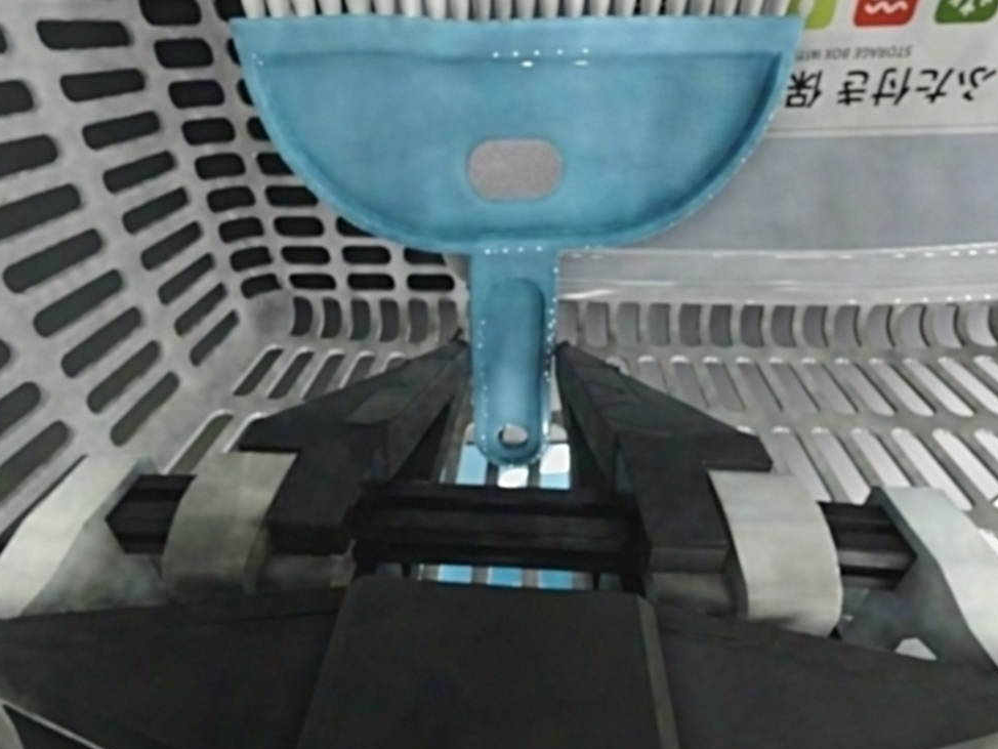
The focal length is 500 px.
(1) how far left or right do the fingers have to go to be in line with the grey basket at pixel [7, 7]
A: left 14.3 centimeters
B: right 14.3 centimeters
Solution: A: left 14.3 centimeters
(2) How far is the grey basket at pixel [7, 7] displaced vertically from the end effector's aim, in the end effector frame?
A: up 9.3 centimeters
B: down 9.3 centimeters
Solution: A: up 9.3 centimeters
(3) Advance the TCP 3.4 centimeters along its approach direction: would it remain short of the grey basket at pixel [7, 7]?
A: No
B: Yes
Solution: A: No
